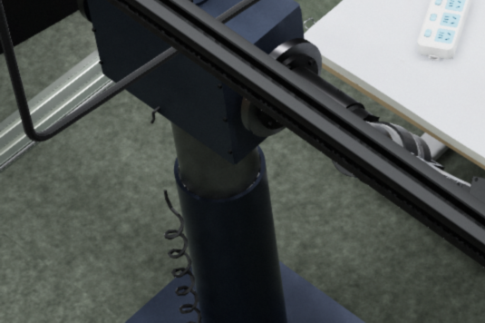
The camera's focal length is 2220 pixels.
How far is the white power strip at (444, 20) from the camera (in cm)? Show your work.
Actual span ≈ 7.4 cm
Edges: (426, 14), (463, 26)
Span in the image = sqrt((463 - 426)^2 + (26 - 14)^2) = 39 px
Distance = focal length * actual span / span in the image = 2220 * 7.4 / 39 = 421.2 cm
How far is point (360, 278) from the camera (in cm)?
463.9
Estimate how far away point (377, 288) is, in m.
4.620
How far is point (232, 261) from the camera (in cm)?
386.1
